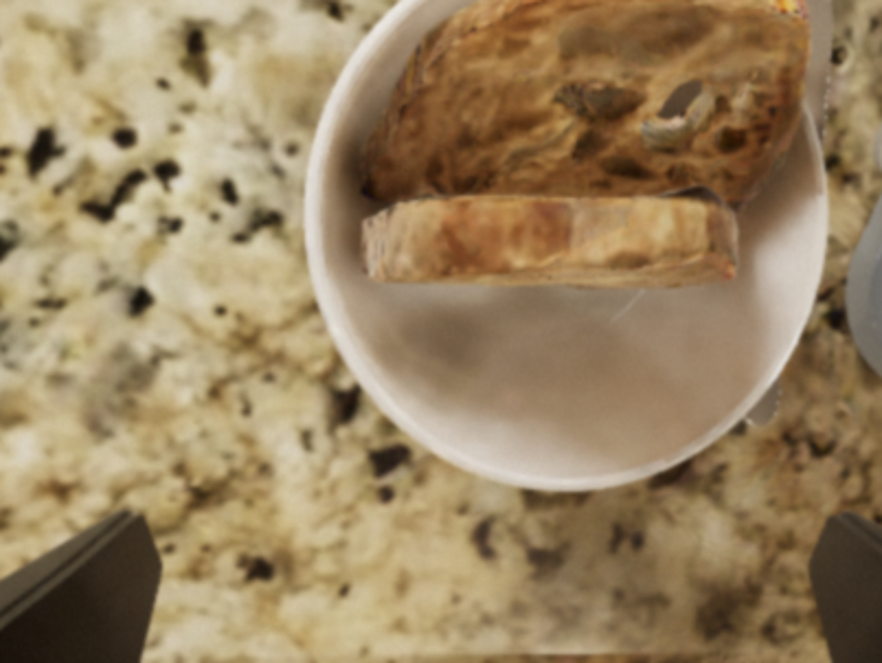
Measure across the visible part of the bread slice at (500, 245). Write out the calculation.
Actual size ≈ 6.8 cm
Edge pixels: (360, 252), (737, 234)
Size in the image = sqrt((737 - 360)^2 + (252 - 234)^2) = 377 px
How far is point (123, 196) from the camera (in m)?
0.233
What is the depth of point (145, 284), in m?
0.235
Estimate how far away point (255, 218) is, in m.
0.240
